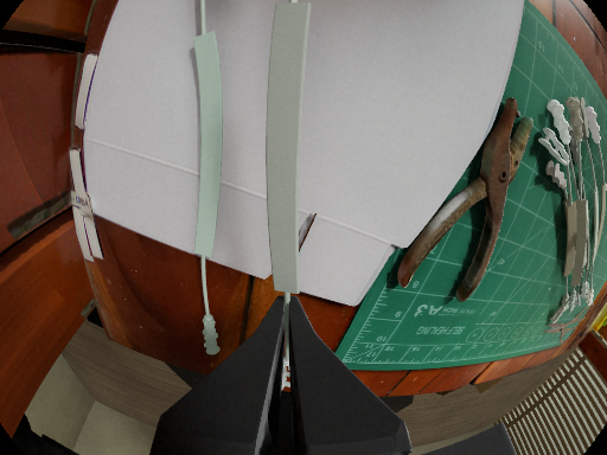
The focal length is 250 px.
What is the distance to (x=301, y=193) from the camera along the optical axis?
11.3 centimetres

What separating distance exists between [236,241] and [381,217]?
0.074m

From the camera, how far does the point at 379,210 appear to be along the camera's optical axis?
0.115 m

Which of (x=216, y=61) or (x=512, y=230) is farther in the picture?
(x=512, y=230)

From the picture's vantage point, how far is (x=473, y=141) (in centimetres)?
9.7

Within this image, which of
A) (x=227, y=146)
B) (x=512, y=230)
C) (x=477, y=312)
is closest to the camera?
(x=227, y=146)

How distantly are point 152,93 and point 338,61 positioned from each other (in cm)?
8.6

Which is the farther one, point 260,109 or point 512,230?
point 512,230

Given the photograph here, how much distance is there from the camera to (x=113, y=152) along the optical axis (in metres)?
0.102

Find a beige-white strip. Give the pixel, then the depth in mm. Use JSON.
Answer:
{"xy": [582, 223], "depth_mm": 107}

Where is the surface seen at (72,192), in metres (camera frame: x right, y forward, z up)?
(-0.147, 0.109, 0.022)

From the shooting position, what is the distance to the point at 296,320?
7.9 cm

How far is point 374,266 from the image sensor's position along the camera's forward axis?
5.04 inches

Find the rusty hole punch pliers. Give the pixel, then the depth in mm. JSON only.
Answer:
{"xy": [494, 170], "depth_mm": 98}

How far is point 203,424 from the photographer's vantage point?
0.032 metres

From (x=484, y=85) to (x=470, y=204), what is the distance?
0.062 m

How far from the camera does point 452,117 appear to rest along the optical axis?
94 mm

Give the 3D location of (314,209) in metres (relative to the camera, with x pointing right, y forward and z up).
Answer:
(0.005, 0.116, 0.009)

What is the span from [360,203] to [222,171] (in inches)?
2.61
